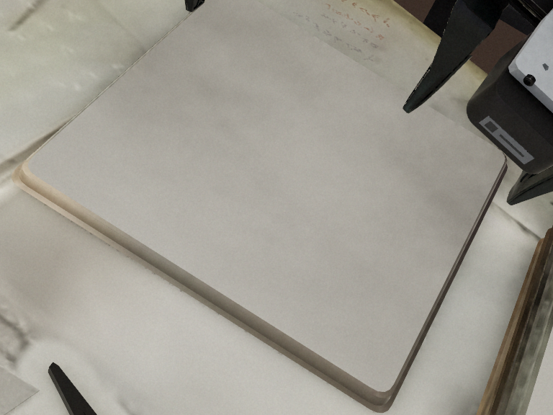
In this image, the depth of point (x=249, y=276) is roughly 46 cm.
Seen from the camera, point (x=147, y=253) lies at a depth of 46 cm.
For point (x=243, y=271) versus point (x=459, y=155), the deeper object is point (x=459, y=155).
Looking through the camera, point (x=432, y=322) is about 49 cm away.
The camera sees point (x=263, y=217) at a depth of 49 cm.
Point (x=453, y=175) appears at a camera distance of 56 cm.
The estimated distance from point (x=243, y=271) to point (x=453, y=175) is 16 cm.
